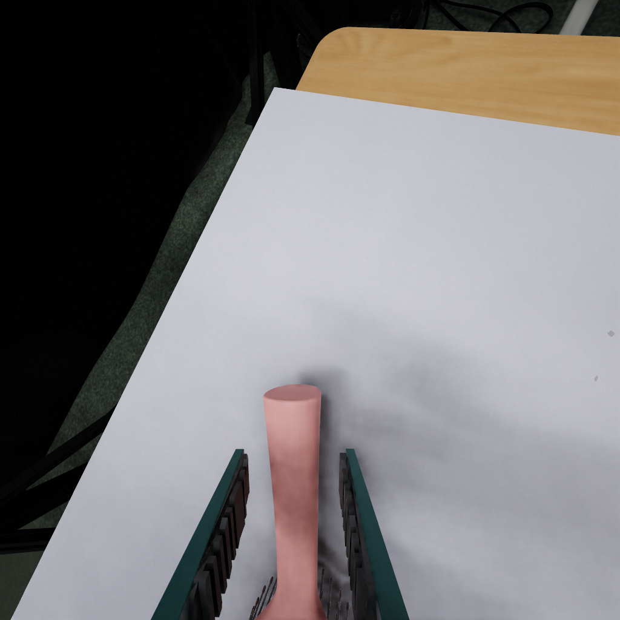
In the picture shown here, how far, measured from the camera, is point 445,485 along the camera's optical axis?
0.108 metres

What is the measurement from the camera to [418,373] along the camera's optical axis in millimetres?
118

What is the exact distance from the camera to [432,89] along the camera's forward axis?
0.161 metres

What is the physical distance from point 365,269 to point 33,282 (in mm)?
1222

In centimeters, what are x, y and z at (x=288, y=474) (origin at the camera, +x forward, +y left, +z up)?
(9.3, 1.0, -7.8)

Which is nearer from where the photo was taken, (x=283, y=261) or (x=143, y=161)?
(x=283, y=261)

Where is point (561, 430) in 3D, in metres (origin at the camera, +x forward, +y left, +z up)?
(0.100, -0.128, -0.061)

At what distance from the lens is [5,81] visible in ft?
1.810

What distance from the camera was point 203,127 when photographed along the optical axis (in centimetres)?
93.0

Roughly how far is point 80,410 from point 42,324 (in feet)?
1.592

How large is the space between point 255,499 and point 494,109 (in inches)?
12.83

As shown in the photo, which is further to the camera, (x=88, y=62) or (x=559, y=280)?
(x=88, y=62)

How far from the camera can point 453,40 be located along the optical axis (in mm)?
162

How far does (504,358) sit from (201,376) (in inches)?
7.73

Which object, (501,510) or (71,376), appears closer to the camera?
(501,510)

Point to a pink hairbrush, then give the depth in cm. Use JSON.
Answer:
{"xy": [293, 438], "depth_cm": 9.2}

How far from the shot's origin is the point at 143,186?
87.0 centimetres

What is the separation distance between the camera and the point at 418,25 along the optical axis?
33.55 inches
